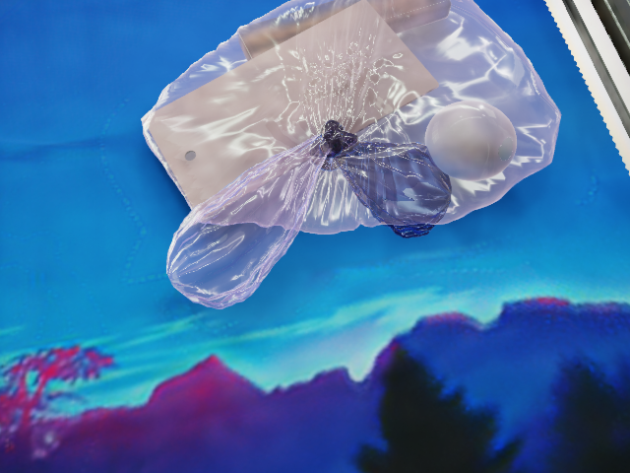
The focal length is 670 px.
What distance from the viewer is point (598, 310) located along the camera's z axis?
1.440 feet

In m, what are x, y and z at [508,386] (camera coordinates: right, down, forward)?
(0.121, 0.094, 0.417)

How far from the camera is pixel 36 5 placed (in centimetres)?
56.7

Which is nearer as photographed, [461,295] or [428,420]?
[428,420]

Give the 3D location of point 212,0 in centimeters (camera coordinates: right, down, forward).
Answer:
(-8.8, -20.2, 56.9)

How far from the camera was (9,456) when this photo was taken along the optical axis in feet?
1.313

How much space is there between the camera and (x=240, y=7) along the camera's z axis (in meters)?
0.565

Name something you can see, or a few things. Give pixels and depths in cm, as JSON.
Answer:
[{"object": "plastic bag", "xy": [343, 150], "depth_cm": 43.9}]

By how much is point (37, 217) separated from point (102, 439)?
0.554 ft

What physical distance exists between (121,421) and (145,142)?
0.207 metres

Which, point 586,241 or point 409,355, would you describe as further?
point 586,241

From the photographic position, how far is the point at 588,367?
0.422 metres

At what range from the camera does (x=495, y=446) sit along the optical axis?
0.400m

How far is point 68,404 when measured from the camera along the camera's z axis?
414 mm

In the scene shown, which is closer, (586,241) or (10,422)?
(10,422)

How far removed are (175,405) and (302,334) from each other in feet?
0.298

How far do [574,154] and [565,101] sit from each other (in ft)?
0.162

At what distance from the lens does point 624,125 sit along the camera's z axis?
1.701 ft
